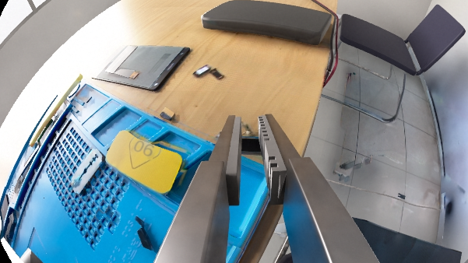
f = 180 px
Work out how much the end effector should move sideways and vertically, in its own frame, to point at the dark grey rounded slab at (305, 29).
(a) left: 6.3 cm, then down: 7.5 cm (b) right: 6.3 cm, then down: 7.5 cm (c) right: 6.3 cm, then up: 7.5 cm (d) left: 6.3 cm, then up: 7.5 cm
(c) right: 6.3 cm, then up: 7.5 cm
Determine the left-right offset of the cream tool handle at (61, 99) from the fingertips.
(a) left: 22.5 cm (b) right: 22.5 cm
(a) left: 22.5 cm
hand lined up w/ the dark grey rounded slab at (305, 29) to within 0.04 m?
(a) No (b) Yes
(a) No
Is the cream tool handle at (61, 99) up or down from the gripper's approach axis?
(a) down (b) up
(b) up
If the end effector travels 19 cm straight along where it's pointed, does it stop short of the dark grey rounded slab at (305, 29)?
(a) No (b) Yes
(a) No
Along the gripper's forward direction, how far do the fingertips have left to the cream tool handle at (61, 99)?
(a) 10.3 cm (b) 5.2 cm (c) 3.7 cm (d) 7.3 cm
(b) 5.2 cm
